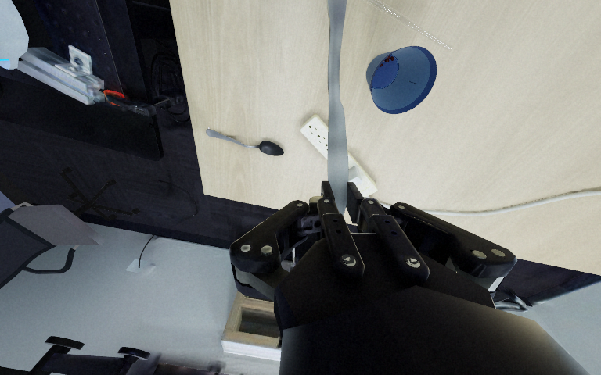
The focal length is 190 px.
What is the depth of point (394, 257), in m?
0.076
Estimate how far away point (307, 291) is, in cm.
6.8
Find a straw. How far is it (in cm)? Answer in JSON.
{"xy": [429, 33], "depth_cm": 30.7}
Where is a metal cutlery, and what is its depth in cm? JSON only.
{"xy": [336, 109], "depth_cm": 17.1}
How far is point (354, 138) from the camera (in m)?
0.440
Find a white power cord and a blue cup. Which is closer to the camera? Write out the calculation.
White power cord: at (509, 210), depth ≈ 51.5 cm
Blue cup: at (385, 86), depth ≈ 36.7 cm
Depths: 36.7 < 51.5
Closer to the camera: blue cup
